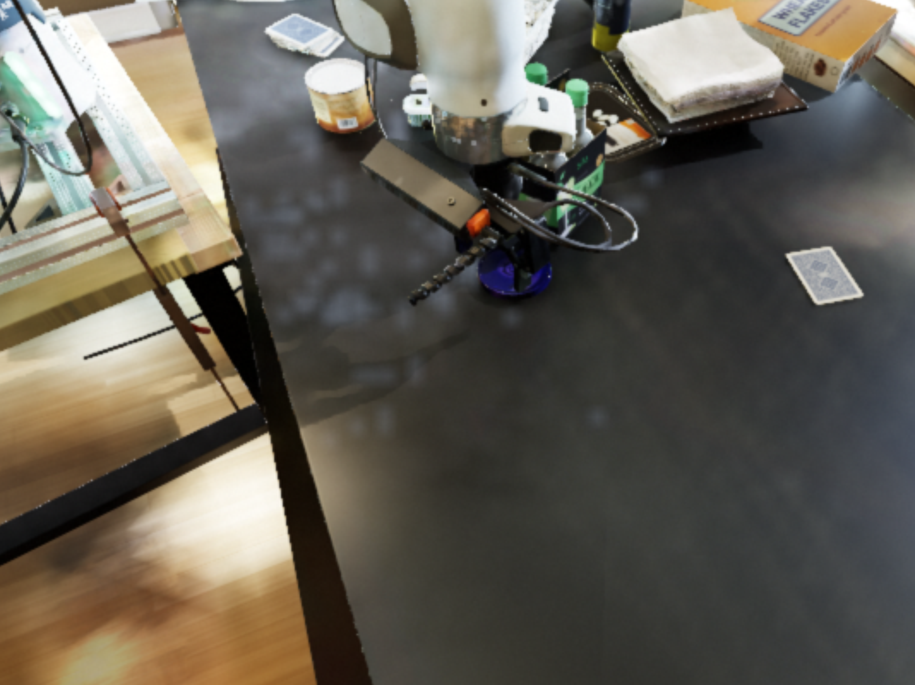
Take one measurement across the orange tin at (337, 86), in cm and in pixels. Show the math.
Physical size ≈ 10.6 cm
Opposite edges: (332, 60), (346, 133)
Size in pixels = sqrt((346 - 332)^2 + (133 - 60)^2) = 74 px
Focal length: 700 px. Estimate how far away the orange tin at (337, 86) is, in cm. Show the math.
Depth = focal length * physical size / size in pixels = 700 * 10.6 / 74 = 100.3 cm
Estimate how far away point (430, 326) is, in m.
0.794
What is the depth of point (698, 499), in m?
0.678
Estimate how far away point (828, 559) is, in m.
0.646
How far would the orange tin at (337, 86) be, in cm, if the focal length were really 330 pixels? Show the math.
Depth = focal length * physical size / size in pixels = 330 * 10.6 / 74 = 47.3 cm
